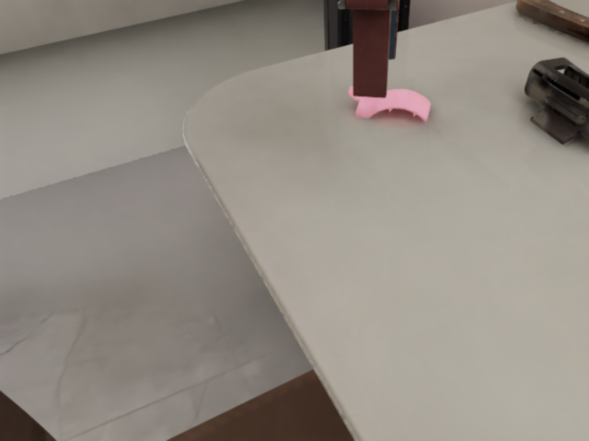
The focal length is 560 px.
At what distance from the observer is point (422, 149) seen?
41.7cm

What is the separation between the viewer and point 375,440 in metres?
0.249

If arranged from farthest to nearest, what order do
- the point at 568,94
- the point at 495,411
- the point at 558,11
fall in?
1. the point at 558,11
2. the point at 568,94
3. the point at 495,411

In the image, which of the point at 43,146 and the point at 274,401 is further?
the point at 43,146

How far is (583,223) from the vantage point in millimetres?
346

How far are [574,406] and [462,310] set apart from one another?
0.228 feet

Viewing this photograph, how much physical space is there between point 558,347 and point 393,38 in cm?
22.6

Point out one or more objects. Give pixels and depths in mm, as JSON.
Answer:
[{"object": "black hair clip", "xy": [561, 112], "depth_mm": 412}]

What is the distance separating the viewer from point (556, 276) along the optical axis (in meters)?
0.316

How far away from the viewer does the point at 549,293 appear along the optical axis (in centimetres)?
30.6

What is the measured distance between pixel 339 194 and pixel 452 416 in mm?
171

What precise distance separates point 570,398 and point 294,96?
1.067 feet

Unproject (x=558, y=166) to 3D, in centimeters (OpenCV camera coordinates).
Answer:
(18.3, -3.7, 39.1)

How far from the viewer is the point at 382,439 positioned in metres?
0.250

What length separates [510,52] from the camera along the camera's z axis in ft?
1.730

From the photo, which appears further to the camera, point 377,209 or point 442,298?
point 377,209

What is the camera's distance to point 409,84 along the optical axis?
49.4cm

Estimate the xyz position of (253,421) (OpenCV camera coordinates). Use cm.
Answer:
(-4.5, 22.2, 62.1)
